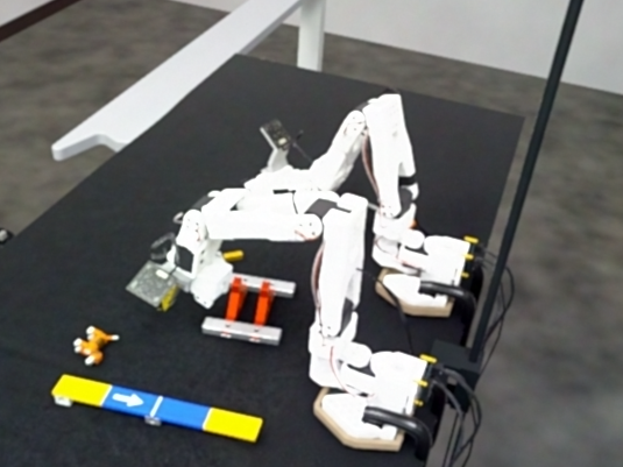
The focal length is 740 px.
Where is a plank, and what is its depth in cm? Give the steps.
Location: (222, 419)
Opposite edges: (56, 387), (257, 433)
Size in the image = sqrt((257 - 56)^2 + (433 - 387)^2) = 206 px
True size: about 23.0 cm
Depth = focal length * true size / size in the image = 740 * 23.0 / 206 = 82.6 cm
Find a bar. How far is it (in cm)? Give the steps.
Location: (245, 330)
Opposite edges: (203, 324), (280, 337)
Size in the image = sqrt((280 - 203)^2 + (337 - 324)^2) = 78 px
True size: about 9.7 cm
Depth = focal length * true size / size in the image = 740 * 9.7 / 78 = 92.0 cm
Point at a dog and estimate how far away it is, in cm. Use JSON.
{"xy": [99, 341], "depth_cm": 88.3}
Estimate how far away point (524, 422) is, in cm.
184.1
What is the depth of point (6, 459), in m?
0.761
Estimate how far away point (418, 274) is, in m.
1.022
